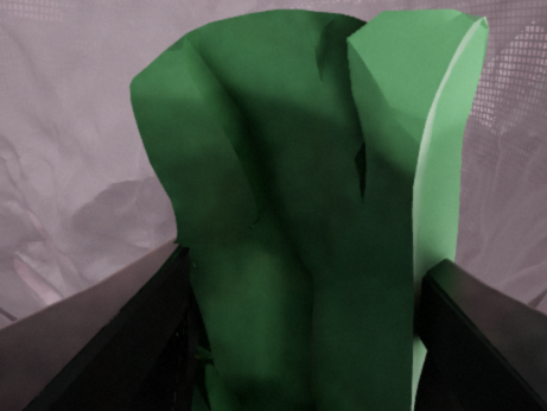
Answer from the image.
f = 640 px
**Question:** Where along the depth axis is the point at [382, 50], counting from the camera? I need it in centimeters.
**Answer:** 6.9

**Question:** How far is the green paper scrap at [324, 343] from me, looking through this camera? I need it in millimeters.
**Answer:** 104

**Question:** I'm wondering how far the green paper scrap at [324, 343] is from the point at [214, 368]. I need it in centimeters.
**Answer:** 2.0

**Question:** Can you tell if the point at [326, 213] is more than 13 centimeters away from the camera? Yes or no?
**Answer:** no

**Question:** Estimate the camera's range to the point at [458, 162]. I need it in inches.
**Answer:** 3.3

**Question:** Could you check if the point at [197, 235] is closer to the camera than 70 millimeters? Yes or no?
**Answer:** no

